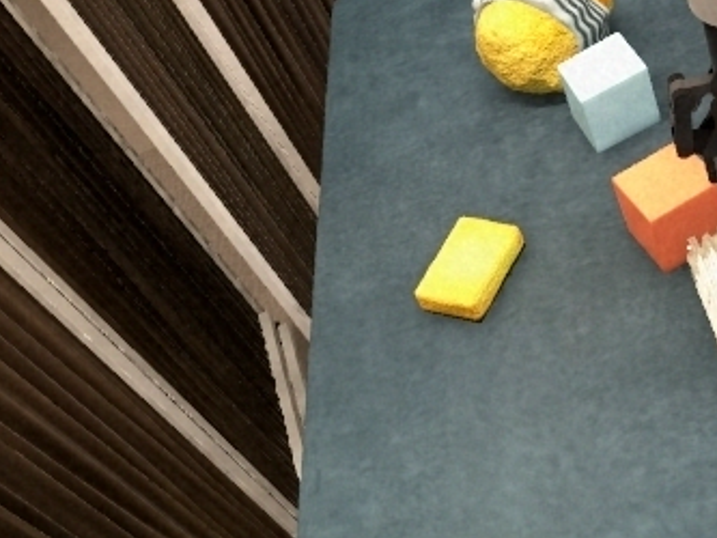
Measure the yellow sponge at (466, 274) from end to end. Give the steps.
Actual size ≈ 10.5 cm
Edge pixels: (443, 315), (497, 222)
Size in pixels = sqrt((497 - 443)^2 + (315 - 222)^2) = 108 px
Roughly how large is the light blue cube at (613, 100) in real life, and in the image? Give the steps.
Actual size ≈ 9.5 cm
Edge pixels: (587, 49), (632, 135)
Size in pixels = sqrt((632 - 587)^2 + (135 - 49)^2) = 97 px
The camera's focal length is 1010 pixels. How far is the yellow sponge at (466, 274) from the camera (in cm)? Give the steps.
Distance = focal length * actual size / size in pixels = 1010 * 10.5 / 108 = 98.2 cm
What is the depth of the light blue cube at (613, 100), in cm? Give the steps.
Distance = focal length * actual size / size in pixels = 1010 * 9.5 / 97 = 98.9 cm
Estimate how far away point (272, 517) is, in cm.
154.1
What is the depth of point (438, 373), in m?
0.941
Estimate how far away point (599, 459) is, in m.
0.826
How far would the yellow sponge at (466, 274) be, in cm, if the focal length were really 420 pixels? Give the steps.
Distance = focal length * actual size / size in pixels = 420 * 10.5 / 108 = 40.8 cm
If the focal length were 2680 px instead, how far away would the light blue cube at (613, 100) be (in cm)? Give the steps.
Distance = focal length * actual size / size in pixels = 2680 * 9.5 / 97 = 262.5 cm
